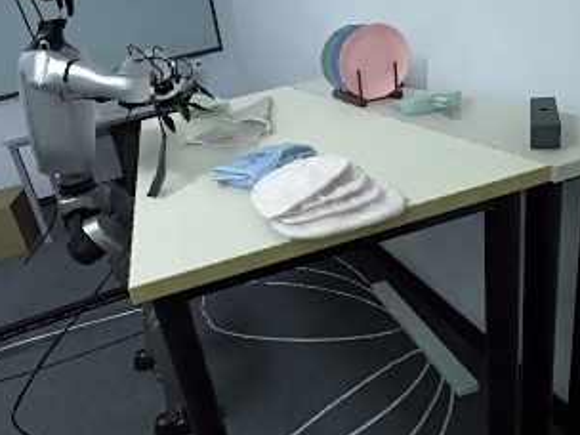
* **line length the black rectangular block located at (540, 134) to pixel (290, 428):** 96.5 centimeters.
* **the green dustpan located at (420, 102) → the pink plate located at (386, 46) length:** 26.9 centimeters.
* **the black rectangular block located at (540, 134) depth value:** 68.9 centimeters.
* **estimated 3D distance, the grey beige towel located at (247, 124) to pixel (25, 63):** 57.6 centimeters.
